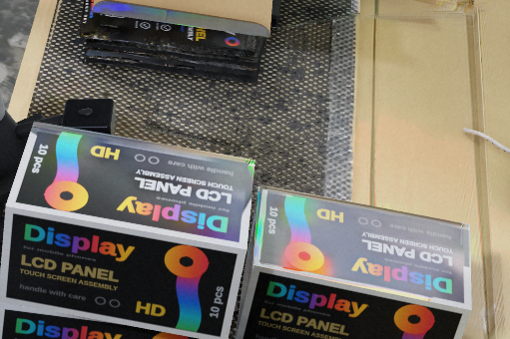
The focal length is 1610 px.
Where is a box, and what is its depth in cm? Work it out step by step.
Location: (185, 208)
Edge pixels: (5, 209), (246, 252)
Size in the image = sqrt((246 - 5)**2 + (252 - 209)**2) = 245 px
Real size ~ 18.0 cm
Distance from the camera = focal length * real size / size in the image = 1610 * 18.0 / 245 = 118.3 cm
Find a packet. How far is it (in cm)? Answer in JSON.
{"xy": [230, 64], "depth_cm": 163.4}
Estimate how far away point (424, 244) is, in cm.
134.0
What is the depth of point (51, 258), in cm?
121.7
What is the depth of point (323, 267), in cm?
130.9
